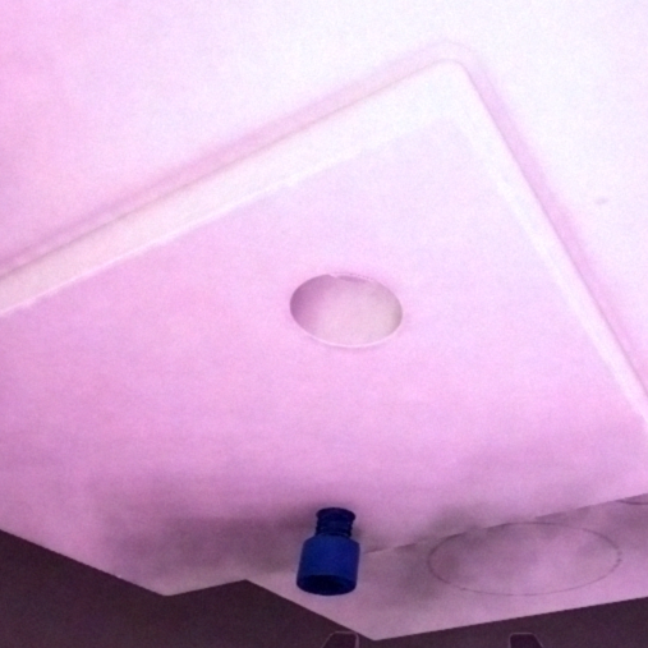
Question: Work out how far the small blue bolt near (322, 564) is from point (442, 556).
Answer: That's roughly 0.079 metres.

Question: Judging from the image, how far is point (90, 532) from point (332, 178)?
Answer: roughly 0.129 metres

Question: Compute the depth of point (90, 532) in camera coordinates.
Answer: I'd estimate 0.171 metres.

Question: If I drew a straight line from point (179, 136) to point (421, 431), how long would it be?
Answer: It's about 0.068 metres.

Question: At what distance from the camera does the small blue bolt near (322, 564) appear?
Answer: About 0.138 metres.

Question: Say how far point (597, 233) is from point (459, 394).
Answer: I get 0.037 metres.

